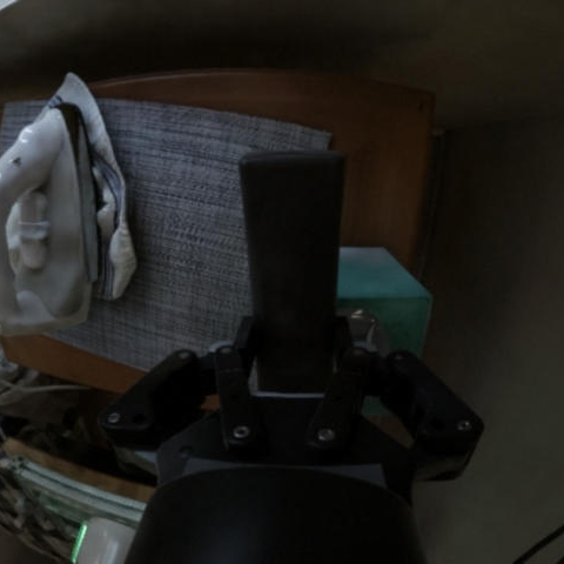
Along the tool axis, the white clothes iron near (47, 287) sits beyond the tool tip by 7 centimetres.
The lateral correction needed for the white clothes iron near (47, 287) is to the left.
